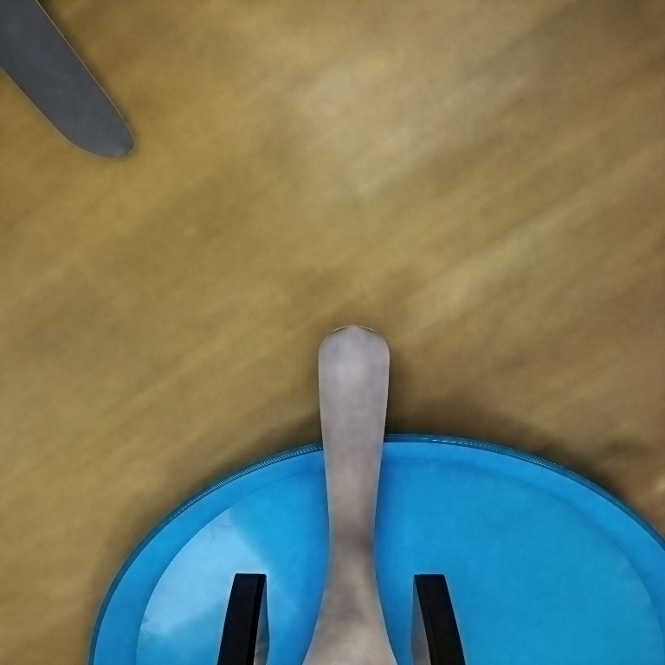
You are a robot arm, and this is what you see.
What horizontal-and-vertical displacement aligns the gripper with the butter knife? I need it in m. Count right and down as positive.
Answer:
(-0.066, -0.112)
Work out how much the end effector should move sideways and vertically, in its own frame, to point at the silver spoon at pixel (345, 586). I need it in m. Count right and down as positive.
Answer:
(0.002, 0.013)
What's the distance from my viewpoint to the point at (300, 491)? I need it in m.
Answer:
0.164
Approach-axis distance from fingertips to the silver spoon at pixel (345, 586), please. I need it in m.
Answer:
0.020
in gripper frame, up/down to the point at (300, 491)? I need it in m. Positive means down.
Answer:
-0.010
